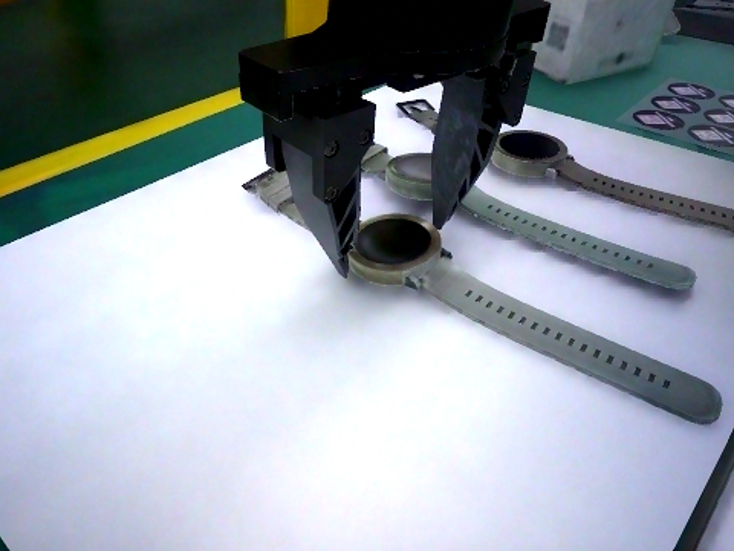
Quick one: the grey watch seen at 412,247 nearer the lens than the point at 587,369?
Options: Yes | No
No
Guess how far the point at 0,464 is from the lens.
Options: 9.8 centimeters | 18.5 centimeters
18.5 centimeters
Checking: how far is the point at 630,208 from my camera right now?
Options: 72.1 centimeters | 33.2 centimeters
33.2 centimeters
Estimate the real-world distance between the point at 89,248 and the grey watch seen at 412,247.
Options: 32.3 centimeters | 16.5 centimeters
16.5 centimeters
